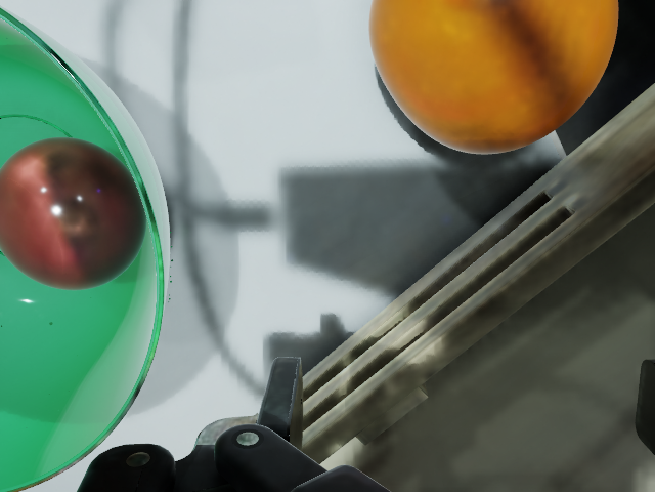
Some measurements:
From where the picture was taken, the point at (646, 261) is about 9.4 in away.
From where the picture was taken, the point at (356, 5) is about 8.5 in away.
From where the picture was taken, the point at (296, 464) is about 4.0 in away.
From where the picture was taken, the point at (293, 32) is about 8.7 in away.
